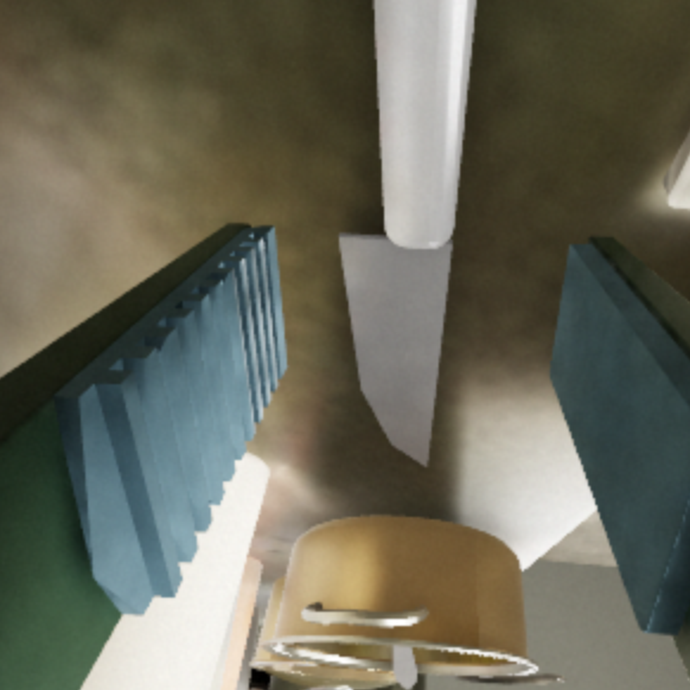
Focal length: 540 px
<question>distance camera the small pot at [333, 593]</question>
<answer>377 millimetres</answer>
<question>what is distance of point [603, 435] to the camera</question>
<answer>58 millimetres</answer>
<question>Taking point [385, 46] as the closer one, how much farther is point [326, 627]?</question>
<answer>259 millimetres</answer>
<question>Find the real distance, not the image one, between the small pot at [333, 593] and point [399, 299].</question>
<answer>267 millimetres</answer>
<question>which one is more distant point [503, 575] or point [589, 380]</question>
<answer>point [503, 575]</answer>
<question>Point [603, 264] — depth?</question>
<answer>66 millimetres</answer>
